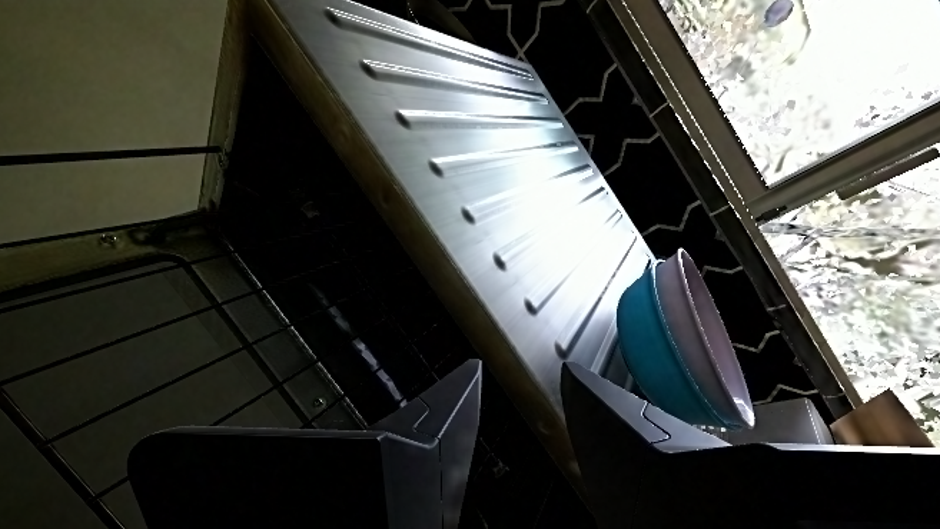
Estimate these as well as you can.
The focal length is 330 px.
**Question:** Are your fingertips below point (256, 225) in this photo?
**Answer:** yes

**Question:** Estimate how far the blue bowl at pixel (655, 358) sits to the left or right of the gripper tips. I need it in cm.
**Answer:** right 8.2 centimeters

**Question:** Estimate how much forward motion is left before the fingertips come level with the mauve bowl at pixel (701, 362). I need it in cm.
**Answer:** about 5.8 centimeters

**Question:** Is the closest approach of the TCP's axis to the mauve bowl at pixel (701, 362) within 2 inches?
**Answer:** no

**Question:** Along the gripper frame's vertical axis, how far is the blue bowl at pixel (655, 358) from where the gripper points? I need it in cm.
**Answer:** down 2.9 centimeters

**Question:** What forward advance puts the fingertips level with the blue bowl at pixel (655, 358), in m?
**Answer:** about 0.073 meters

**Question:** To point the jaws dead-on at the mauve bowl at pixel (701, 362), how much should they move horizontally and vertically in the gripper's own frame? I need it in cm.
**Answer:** right 9.7 centimeters; down 2.3 centimeters

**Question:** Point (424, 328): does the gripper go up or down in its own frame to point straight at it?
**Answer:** down

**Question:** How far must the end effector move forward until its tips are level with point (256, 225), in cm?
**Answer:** about 18.0 centimeters

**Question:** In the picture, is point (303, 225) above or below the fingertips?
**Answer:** above

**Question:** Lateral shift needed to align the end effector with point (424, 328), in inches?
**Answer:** left 3.5 inches

